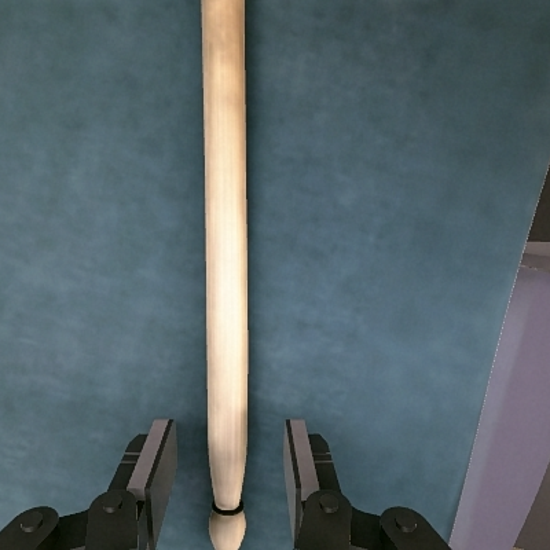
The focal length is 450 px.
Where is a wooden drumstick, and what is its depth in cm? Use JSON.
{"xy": [223, 377], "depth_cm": 16.3}
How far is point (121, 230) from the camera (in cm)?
17.4
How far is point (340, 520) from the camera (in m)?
0.114
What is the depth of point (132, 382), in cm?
17.8
